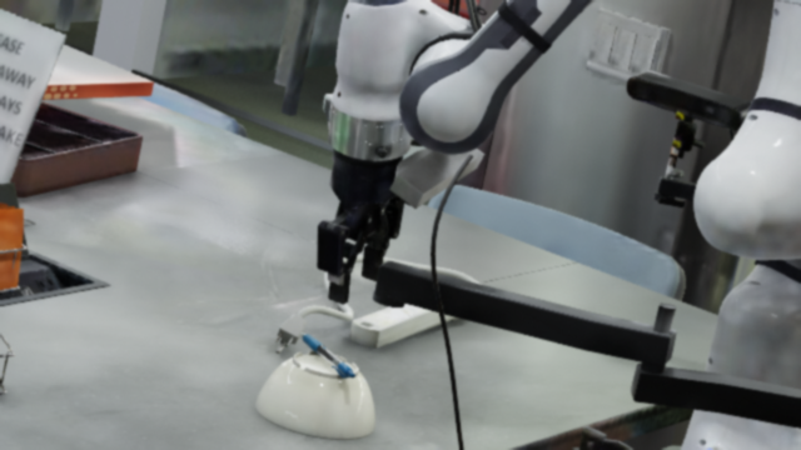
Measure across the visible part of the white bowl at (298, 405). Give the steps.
True size ≈ 12.1 cm
Edge pixels: (263, 385), (374, 404)
Apparent size = sqrt((374 - 263)^2 + (404 - 385)^2) = 113 px
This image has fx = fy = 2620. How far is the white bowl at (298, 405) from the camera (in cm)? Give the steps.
Depth = focal length * true size / apparent size = 2620 * 12.1 / 113 = 280.5 cm
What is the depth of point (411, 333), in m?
3.166
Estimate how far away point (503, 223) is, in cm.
420.6
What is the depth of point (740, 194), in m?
2.470
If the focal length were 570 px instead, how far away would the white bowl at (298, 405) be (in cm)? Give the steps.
Depth = focal length * true size / apparent size = 570 * 12.1 / 113 = 61.0 cm
